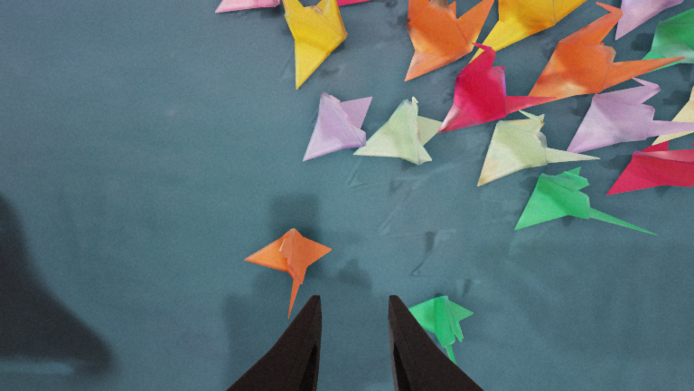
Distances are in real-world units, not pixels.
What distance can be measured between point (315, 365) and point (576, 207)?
17.1 cm

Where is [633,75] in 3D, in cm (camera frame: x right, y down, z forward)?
(14.2, -5.9, 13.9)

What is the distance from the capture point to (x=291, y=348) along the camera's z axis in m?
0.070

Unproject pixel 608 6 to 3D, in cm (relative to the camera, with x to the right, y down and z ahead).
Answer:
(11.8, -8.5, 12.7)

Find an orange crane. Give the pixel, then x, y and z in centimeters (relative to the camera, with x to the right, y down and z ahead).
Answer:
(291, 253), at (-3.2, 3.4, 16.4)

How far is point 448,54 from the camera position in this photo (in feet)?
0.537

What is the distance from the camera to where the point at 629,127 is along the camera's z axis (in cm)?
16.1

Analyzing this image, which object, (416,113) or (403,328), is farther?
(416,113)

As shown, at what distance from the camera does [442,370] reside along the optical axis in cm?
6.1

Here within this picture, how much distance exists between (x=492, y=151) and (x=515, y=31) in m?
0.069

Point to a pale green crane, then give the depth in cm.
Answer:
(405, 125), 16.8 cm

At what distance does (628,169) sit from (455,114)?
0.112 metres

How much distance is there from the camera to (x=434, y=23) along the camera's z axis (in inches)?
5.97

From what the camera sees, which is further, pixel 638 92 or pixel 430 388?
pixel 638 92

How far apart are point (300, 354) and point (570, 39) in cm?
20.0

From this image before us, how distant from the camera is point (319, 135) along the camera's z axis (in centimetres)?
17.5

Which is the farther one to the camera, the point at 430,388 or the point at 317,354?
the point at 317,354

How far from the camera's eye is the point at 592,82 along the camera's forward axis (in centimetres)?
15.9

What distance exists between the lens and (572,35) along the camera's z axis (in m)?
0.150

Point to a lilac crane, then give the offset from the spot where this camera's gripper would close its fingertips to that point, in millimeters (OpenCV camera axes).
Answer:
(624, 120), offset (154, -84, 53)
